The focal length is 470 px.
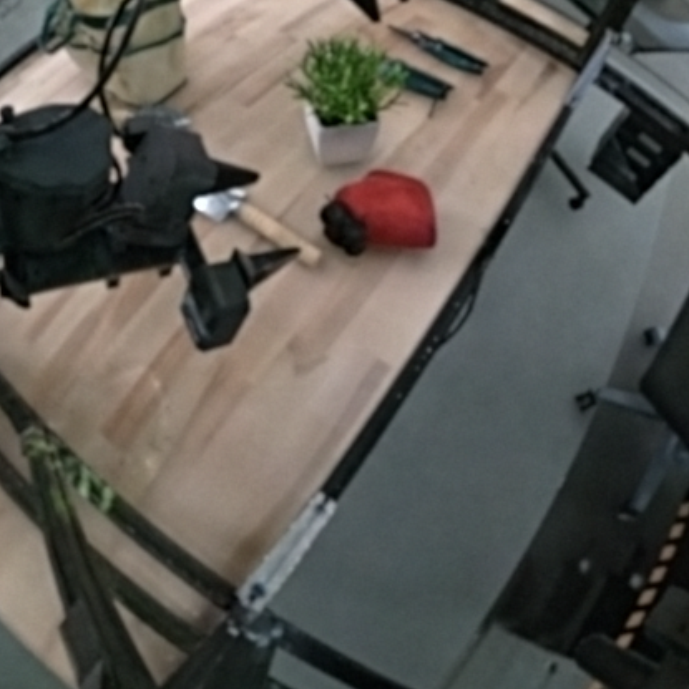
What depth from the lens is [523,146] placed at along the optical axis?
1.736 ft

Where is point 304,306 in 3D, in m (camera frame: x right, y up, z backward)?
(-0.037, 0.035, -0.430)

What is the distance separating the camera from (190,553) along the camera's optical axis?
0.347 metres

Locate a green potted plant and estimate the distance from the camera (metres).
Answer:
(339,130), 0.422 metres

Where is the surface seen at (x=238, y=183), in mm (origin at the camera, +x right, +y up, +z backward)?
(-90, 135, -369)

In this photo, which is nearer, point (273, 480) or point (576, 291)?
point (273, 480)

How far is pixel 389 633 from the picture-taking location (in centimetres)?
110.2

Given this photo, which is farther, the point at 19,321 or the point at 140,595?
the point at 19,321

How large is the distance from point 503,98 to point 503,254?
1001mm

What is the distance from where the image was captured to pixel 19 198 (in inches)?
7.08

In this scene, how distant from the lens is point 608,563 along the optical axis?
120.4cm

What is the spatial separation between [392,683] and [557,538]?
1.125 m

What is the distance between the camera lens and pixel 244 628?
0.835ft

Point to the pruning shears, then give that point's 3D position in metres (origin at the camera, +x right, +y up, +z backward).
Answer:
(470, 67), at (0.176, 0.384, -0.550)

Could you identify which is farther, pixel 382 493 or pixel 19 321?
pixel 382 493

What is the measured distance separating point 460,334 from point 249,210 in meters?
1.063

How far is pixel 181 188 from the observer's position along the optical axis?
0.248m

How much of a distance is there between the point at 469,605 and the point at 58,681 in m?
1.228

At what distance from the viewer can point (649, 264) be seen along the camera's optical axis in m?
1.578
